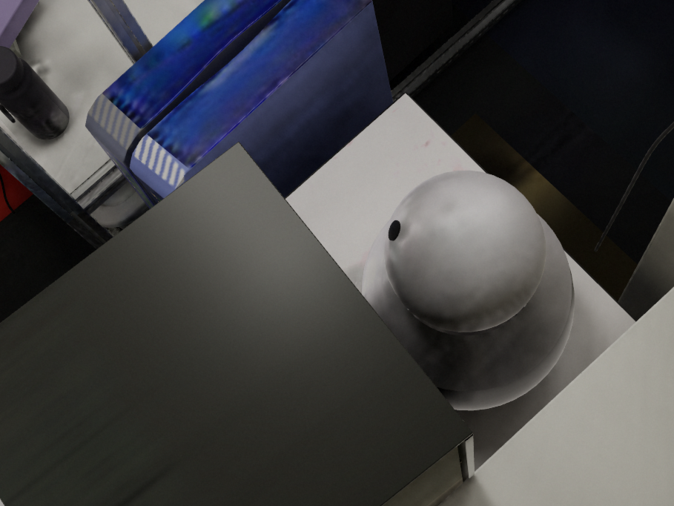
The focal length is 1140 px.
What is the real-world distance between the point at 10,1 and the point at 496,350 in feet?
3.75

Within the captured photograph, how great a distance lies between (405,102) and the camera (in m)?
1.84

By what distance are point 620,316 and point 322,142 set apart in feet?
1.89

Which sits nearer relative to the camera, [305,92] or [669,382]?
[669,382]

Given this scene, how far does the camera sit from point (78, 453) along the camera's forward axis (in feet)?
2.75

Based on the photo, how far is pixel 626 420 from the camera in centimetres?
120.3

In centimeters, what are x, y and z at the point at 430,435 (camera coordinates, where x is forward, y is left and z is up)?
(81.1, -6.6, -13.0)

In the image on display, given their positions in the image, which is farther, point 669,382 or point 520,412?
point 520,412

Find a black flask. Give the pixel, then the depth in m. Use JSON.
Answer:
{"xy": [47, 119], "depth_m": 1.970}

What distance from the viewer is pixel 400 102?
183.7 cm

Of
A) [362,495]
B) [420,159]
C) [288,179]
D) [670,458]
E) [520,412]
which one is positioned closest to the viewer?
[362,495]

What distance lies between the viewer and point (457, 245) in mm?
1245

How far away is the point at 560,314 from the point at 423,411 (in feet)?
2.23

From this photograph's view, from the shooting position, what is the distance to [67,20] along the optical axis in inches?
82.56

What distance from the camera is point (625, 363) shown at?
1218 millimetres

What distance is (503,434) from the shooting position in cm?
168.2

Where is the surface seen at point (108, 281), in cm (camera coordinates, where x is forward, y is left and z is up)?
(86.8, 17.3, -2.2)

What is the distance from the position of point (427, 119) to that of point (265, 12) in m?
0.31
